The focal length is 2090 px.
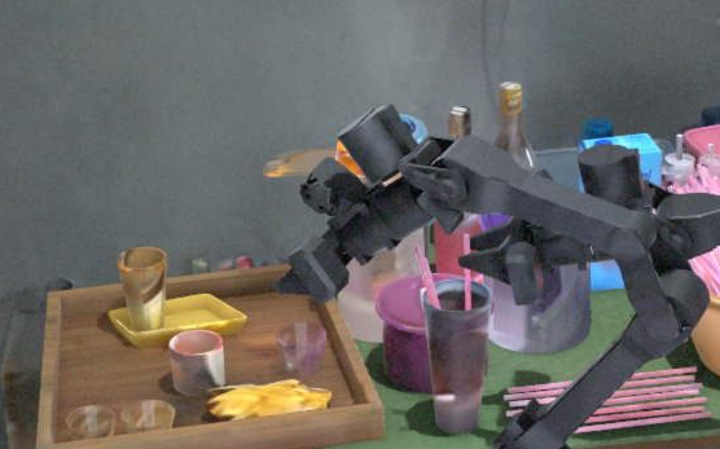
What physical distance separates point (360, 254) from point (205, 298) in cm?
60.5

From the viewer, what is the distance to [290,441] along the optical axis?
247.4 centimetres

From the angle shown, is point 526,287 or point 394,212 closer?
point 394,212

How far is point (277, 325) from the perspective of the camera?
8.967 ft

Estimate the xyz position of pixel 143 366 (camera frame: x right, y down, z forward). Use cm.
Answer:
(-27.4, 18.0, 265.1)

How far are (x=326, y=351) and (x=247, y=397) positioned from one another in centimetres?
17.9

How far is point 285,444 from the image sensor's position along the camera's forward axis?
2.474m

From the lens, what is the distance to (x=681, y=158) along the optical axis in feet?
9.165

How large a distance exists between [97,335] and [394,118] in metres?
0.742

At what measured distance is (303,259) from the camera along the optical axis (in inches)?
84.61

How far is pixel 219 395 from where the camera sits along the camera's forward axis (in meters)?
2.547

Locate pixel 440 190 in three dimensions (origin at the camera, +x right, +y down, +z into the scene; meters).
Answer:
(0.081, -0.034, 2.102)

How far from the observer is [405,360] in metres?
2.573

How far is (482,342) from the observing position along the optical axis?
2446 mm

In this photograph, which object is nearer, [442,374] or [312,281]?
[312,281]

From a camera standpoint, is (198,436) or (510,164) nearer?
(510,164)

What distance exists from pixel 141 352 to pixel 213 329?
9.7 centimetres
